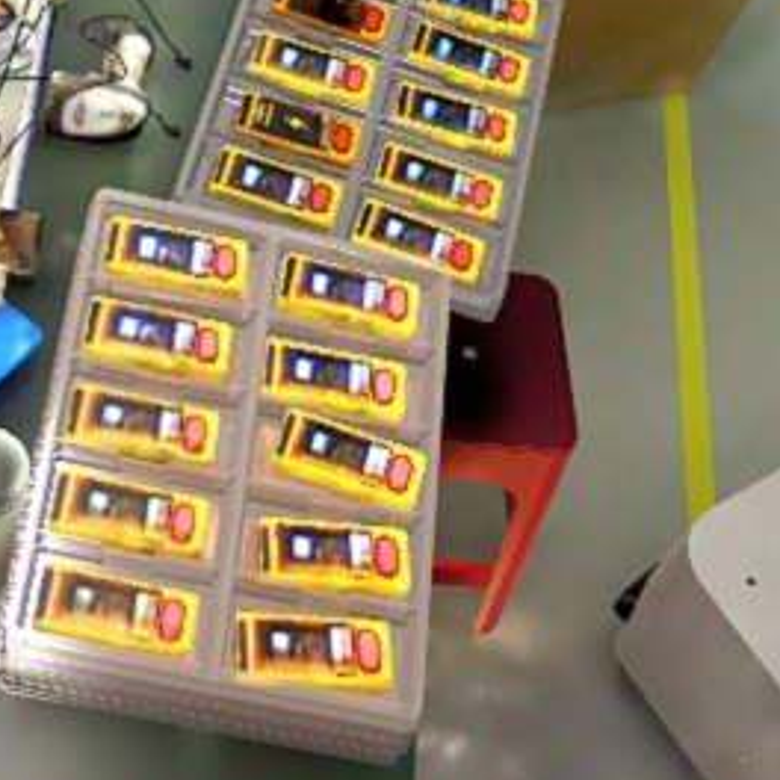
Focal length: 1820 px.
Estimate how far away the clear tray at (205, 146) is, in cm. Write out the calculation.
True span ≈ 34.4 cm
Opposite edges: (224, 48), (534, 152)
Apparent span = √((534 − 224)² + (152 − 48)²) = 327 px
Depth = focal length × true span ÷ apparent span = 1820 × 34.4 ÷ 327 = 191.5 cm
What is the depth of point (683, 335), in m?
2.931
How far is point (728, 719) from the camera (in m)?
2.344
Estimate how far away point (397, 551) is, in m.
1.546
